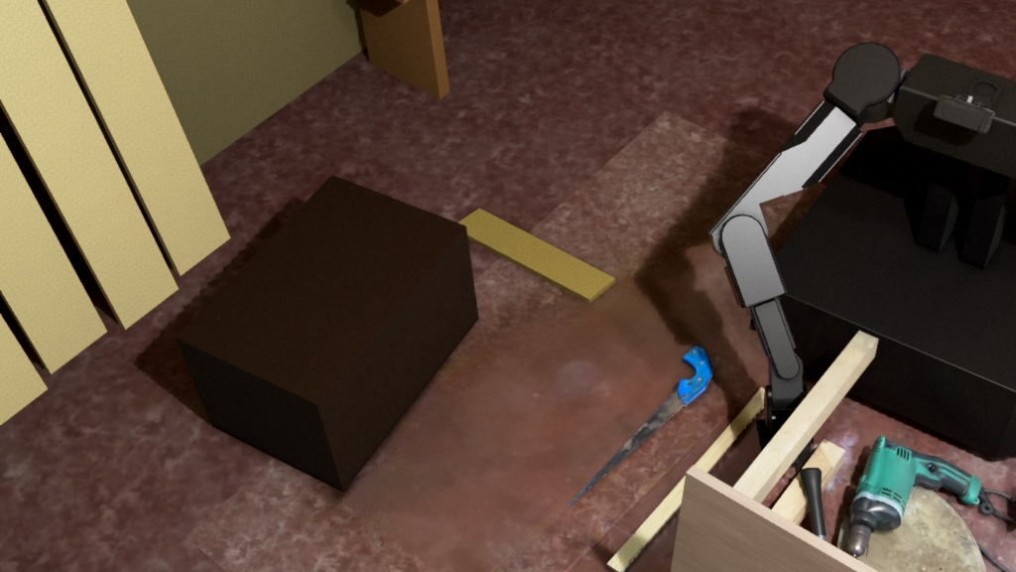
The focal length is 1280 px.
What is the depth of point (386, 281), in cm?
260.8
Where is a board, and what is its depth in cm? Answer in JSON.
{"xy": [540, 262], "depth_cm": 300.5}
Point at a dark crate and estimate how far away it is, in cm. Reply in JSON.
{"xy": [350, 259], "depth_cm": 265.7}
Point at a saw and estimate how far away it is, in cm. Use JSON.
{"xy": [686, 387], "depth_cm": 272.6}
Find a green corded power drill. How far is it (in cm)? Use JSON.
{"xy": [892, 462], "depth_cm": 243.8}
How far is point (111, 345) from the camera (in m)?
2.948
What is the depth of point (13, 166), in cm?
264.2
